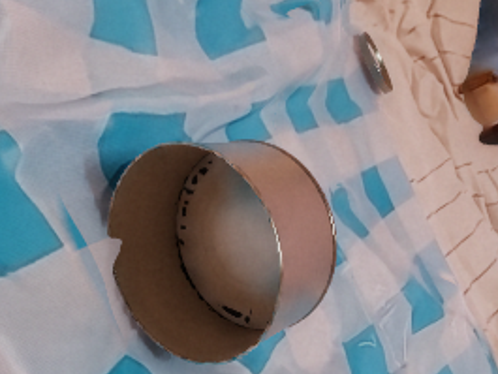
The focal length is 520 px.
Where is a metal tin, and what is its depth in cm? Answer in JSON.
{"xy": [218, 215], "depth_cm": 27.7}
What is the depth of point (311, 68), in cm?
42.9
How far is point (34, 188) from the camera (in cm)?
22.7
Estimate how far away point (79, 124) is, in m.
0.246
